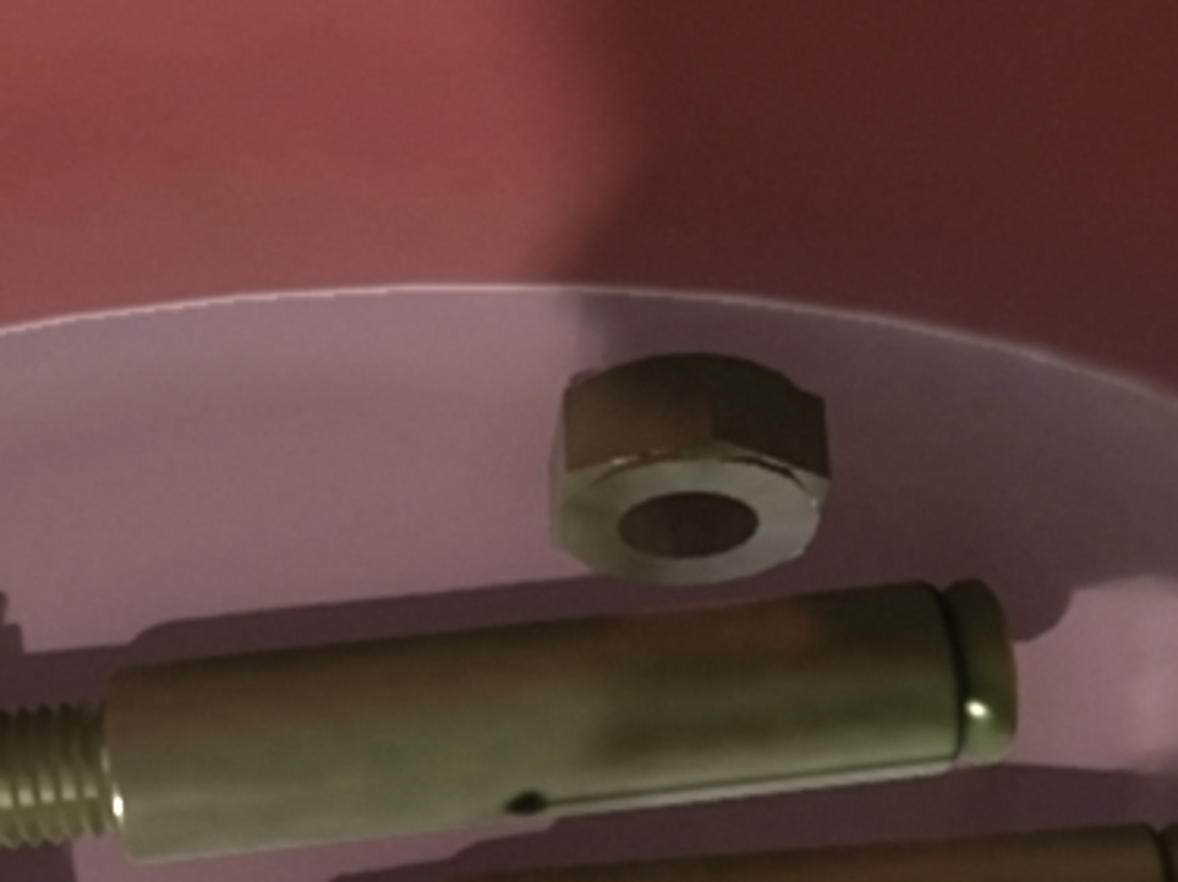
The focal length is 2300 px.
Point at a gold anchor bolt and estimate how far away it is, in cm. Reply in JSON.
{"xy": [171, 738], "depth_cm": 12.5}
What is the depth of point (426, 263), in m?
0.08
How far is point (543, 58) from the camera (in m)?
0.07
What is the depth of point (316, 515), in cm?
12.4
